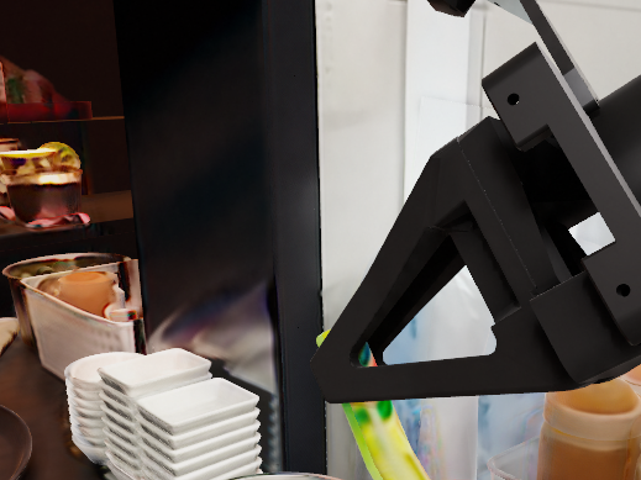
| depth reading for the rectangular sauce dish at column 168, row 363 | 25 inches |
| farther one between point column 184, row 159 and point column 378, row 402 | Point column 184, row 159 |
| distance point column 251, row 301 to the rectangular sauce dish at column 168, row 363 | 5 inches |
